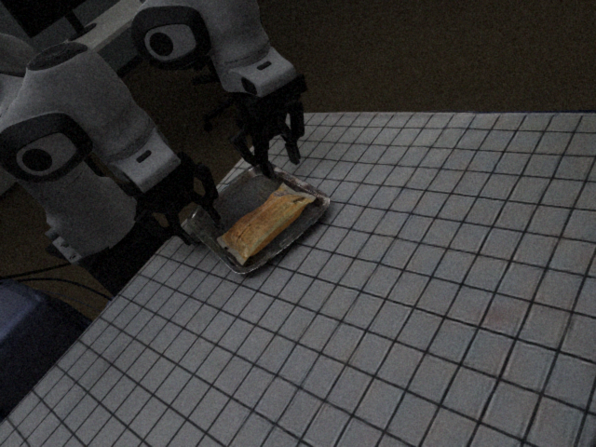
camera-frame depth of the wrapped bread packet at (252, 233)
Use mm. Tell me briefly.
Depth: 752 mm.
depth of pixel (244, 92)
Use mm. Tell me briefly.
Depth: 706 mm.
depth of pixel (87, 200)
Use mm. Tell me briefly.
Depth: 909 mm.
